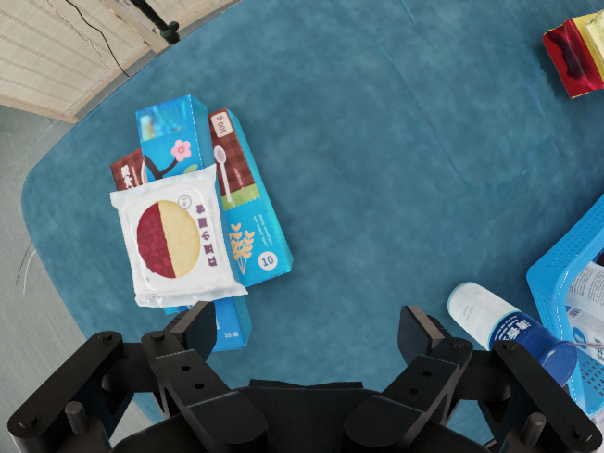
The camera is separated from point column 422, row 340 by 10.9 centimetres.
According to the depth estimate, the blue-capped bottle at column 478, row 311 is 27.6 centimetres from the camera.
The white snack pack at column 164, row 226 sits 21.1 centimetres from the camera.
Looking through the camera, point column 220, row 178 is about 28.4 centimetres away.
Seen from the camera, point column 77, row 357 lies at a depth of 7.7 centimetres.
